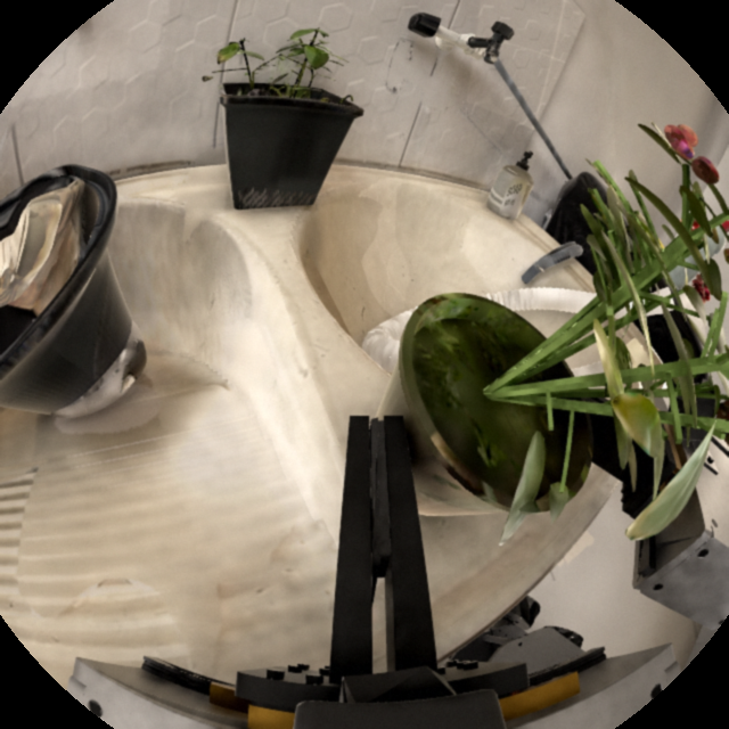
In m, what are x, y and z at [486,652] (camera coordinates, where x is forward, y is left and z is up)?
(0.544, -0.352, -0.826)

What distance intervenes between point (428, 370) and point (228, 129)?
0.913ft

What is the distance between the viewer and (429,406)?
105 millimetres

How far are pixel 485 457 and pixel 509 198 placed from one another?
0.587 m

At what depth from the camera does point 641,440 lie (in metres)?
0.036

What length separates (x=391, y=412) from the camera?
113mm

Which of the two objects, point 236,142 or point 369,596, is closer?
point 369,596

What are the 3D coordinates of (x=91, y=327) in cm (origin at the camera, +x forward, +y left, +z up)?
(19.4, 24.4, 3.3)

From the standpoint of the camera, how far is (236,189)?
26.9 centimetres

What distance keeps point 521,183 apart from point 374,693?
0.661 meters

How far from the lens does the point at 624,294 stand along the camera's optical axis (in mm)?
56

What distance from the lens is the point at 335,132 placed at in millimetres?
247

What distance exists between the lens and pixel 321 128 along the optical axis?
9.33 inches

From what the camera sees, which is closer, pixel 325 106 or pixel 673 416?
pixel 673 416

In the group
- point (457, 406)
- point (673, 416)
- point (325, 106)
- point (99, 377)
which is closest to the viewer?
point (673, 416)

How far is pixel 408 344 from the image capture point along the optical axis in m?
0.103

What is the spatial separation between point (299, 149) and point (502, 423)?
0.307 metres
